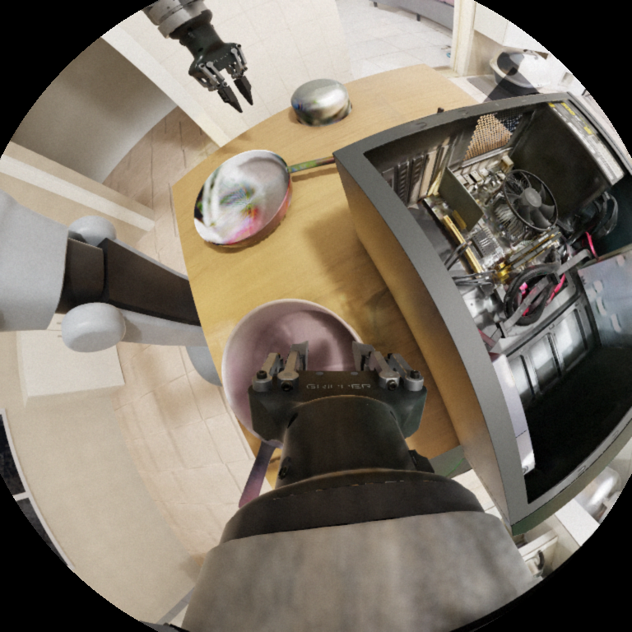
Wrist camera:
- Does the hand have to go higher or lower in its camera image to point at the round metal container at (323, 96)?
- Up.
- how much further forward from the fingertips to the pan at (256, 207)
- 20.6 centimetres.
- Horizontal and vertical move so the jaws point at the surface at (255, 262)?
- Left 11.8 centimetres, then up 8.1 centimetres.
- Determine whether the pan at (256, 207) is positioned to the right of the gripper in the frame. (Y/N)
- N.
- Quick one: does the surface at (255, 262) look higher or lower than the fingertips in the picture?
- Higher.
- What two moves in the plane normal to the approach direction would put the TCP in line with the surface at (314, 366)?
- Left 1.7 centimetres, then down 7.2 centimetres.
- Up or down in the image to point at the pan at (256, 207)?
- Up.
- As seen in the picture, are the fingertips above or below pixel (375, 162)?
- Below.
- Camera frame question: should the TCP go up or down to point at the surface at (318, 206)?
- Up.
